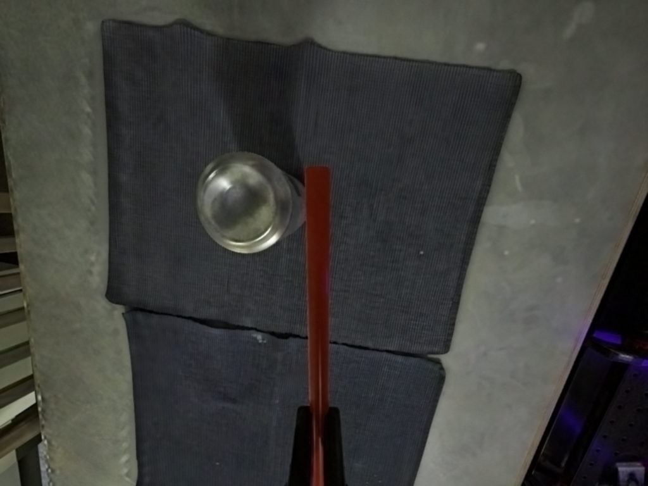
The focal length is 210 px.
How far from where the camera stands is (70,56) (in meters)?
0.238

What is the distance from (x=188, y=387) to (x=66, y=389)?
20.0cm

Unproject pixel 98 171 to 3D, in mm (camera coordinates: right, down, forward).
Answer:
(-277, -88, 260)

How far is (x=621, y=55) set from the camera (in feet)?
0.682

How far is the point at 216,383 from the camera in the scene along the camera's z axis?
0.304 meters

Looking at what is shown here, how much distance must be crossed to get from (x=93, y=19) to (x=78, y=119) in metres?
0.107

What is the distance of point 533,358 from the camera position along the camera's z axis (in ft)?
0.890

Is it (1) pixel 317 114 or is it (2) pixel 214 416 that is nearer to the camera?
(1) pixel 317 114

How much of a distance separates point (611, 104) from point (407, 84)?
20.8 centimetres

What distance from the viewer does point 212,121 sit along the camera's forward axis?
23.9cm

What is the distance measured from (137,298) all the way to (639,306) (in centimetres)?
65.7

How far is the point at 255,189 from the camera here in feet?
0.442

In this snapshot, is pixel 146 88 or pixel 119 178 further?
pixel 119 178

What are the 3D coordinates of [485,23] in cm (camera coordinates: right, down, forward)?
(16.0, -21.8, 20.9)

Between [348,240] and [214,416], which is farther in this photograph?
[214,416]

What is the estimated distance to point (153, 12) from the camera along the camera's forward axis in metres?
0.225

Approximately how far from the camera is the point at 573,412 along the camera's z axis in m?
0.305
